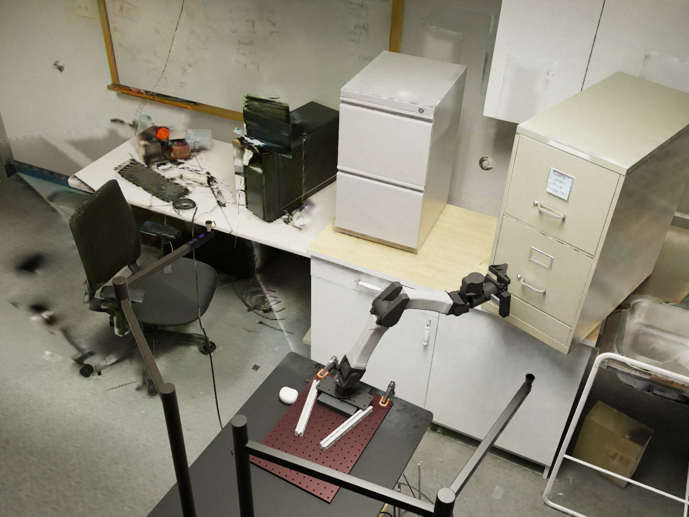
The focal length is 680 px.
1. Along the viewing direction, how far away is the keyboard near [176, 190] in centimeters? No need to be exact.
Around 359 centimetres
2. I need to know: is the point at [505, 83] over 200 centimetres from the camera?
Yep
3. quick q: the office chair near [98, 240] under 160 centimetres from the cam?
Nope
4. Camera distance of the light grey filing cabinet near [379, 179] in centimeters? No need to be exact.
Around 278 centimetres
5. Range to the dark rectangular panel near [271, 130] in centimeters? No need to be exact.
Around 312 centimetres
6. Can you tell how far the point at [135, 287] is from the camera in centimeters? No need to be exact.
Around 335 centimetres
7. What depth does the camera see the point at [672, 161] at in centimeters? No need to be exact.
Around 233 centimetres
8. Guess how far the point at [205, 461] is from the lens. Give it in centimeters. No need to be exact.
Around 218 centimetres
